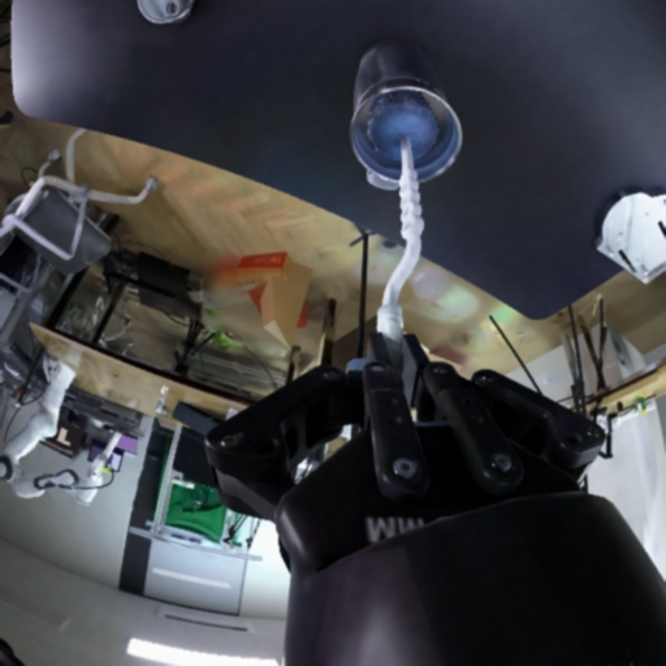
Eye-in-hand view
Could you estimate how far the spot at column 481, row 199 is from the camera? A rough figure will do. About 19 in
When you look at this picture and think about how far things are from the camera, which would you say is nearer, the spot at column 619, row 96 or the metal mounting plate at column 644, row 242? The spot at column 619, row 96
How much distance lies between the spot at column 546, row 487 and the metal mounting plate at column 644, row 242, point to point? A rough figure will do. About 28 in
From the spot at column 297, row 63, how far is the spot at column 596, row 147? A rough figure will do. About 18 in
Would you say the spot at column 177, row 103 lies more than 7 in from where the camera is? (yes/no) Yes
